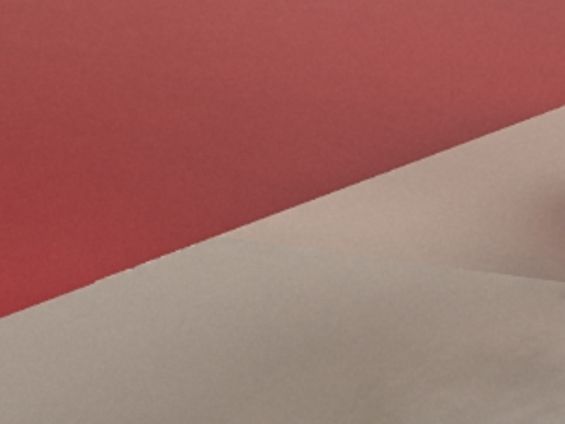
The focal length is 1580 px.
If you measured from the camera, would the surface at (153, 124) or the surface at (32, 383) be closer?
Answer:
the surface at (32, 383)
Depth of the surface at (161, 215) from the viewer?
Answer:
13.0 inches
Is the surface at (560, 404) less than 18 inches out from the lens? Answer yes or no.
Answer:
yes
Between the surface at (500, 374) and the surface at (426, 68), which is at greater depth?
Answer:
the surface at (426, 68)
